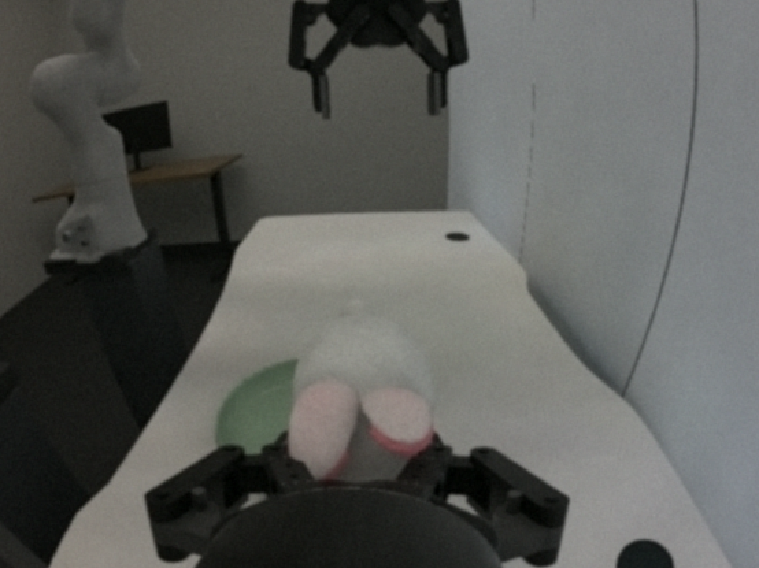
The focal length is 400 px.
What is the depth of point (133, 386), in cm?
77.2
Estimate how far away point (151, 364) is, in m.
0.749
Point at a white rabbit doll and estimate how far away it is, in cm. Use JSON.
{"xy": [351, 423], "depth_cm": 14.6}
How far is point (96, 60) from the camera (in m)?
0.524
